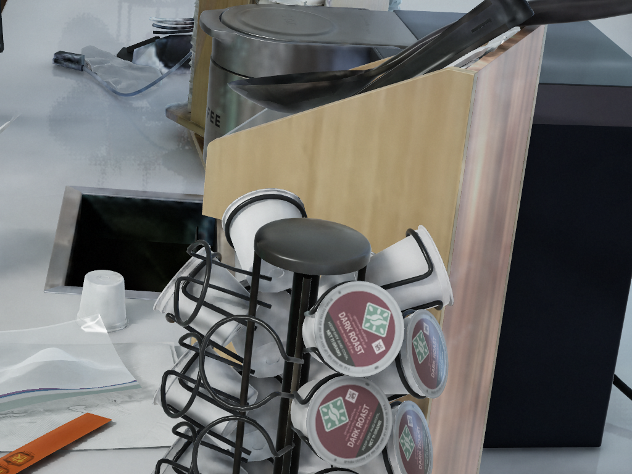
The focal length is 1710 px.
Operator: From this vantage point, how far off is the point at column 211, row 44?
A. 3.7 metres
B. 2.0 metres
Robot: B.
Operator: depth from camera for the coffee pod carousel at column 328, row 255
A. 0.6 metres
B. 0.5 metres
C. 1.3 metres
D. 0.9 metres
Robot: D.
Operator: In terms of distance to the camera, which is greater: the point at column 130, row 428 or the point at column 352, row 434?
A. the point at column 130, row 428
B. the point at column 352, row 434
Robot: A.
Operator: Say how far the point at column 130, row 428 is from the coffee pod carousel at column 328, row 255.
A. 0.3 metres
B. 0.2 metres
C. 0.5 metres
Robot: C.
